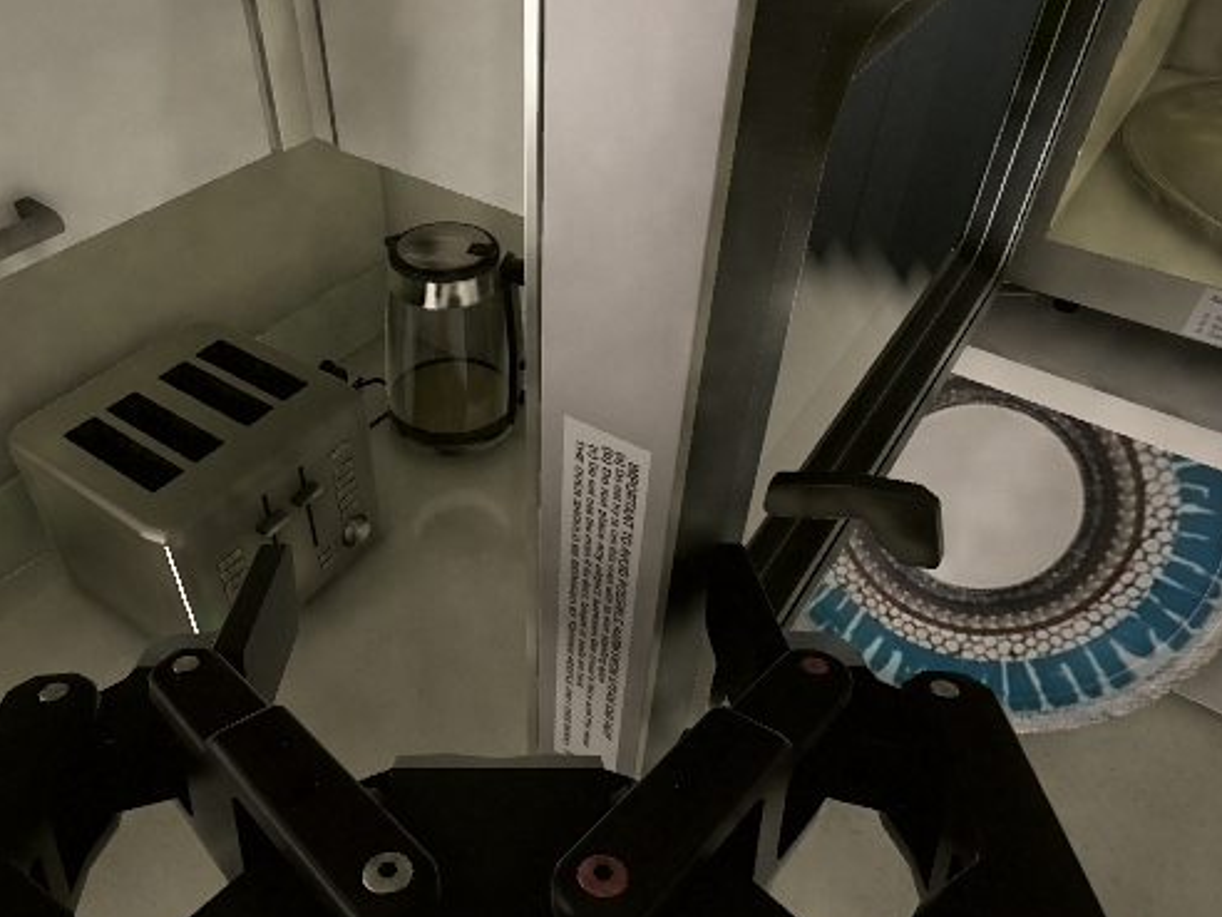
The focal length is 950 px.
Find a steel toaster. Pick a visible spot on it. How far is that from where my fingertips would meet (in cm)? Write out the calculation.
Where the fingertips would meet: at (503, 549), depth ≈ 20.9 cm
Steel toaster: at (227, 441), depth ≈ 91.1 cm
Forward = object depth − fingertip depth = 91.1 − 20.9 = 70.2 cm
Right of the fingertips ≈ -27.3 cm
Down from the fingertips ≈ -1.6 cm
Total distance = √(forward² + right² + down²) = √(70.2² + (-27.3)² + (-1.6)²) = 75.3 cm
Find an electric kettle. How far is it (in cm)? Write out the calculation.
Position in the image: (450, 264)
Opposite edges: (453, 221), (457, 444)
Span in the image = √((457 − 453)² + (444 − 221)²) = 223 px
Actual span ≈ 26.9 cm
Depth = focal length × actual span ÷ span in the image = 950 × 26.9 ÷ 223 = 114.6 cm
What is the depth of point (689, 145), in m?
0.114
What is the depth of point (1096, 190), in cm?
51.3
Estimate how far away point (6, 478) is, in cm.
100.7
